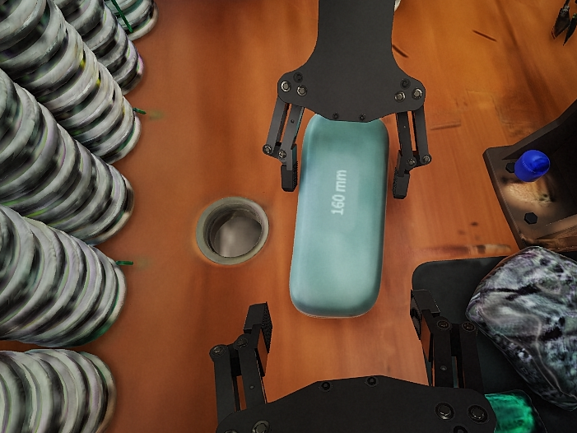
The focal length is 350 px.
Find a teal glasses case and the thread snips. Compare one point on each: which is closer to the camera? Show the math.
Teal glasses case: at (322, 253), depth ≈ 22.4 cm
Thread snips: at (561, 25), depth ≈ 34.3 cm
Compare the depths: 22.4 < 34.3
Closer to the camera: teal glasses case
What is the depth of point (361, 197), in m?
0.239
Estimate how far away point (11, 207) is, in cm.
20.2
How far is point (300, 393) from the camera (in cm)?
12.2
